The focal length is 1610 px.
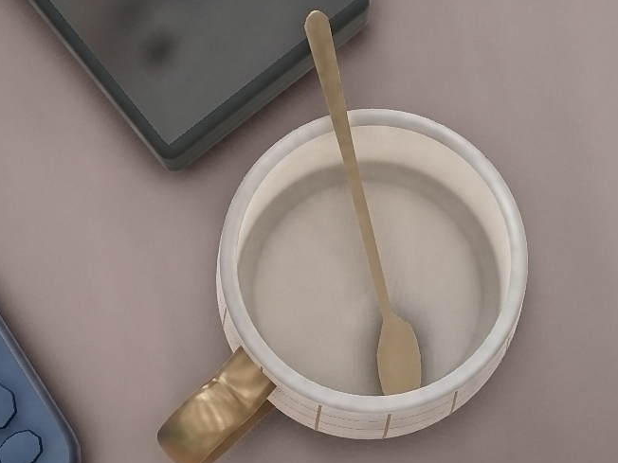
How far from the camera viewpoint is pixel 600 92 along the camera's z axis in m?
0.512

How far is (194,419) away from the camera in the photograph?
1.401ft

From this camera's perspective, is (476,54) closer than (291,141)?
No

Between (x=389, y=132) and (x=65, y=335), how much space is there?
0.419ft

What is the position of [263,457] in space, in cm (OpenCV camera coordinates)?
(-1.4, 6.9, 49.4)

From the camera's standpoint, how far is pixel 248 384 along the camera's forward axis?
0.431m

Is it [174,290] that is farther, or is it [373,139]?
[174,290]

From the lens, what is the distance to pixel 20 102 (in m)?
0.513

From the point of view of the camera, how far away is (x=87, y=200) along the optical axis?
507mm

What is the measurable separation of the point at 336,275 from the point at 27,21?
0.424ft

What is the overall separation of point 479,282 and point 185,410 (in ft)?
0.373

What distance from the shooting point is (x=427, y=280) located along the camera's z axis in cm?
49.6

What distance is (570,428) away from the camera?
494mm

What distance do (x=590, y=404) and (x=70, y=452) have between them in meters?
0.159

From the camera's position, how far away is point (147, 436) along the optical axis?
0.495 meters

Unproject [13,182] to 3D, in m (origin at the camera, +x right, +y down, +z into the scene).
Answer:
(-0.093, -0.016, 0.509)

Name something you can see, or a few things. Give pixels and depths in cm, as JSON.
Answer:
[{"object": "spoon", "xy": [390, 361], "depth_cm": 47.9}]
